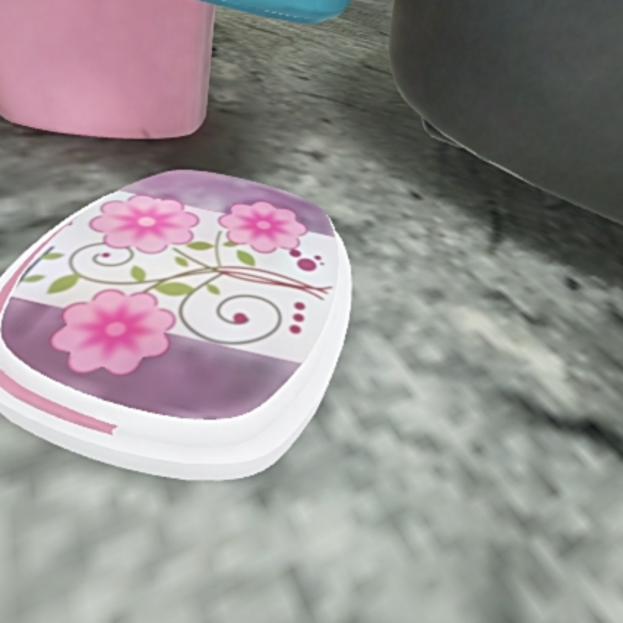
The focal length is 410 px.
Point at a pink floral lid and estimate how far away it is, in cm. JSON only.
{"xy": [179, 351], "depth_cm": 14.5}
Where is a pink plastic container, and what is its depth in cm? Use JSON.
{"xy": [95, 22], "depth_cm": 24.2}
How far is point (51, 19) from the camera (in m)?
0.238
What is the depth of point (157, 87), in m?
0.279
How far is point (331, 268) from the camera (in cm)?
19.2
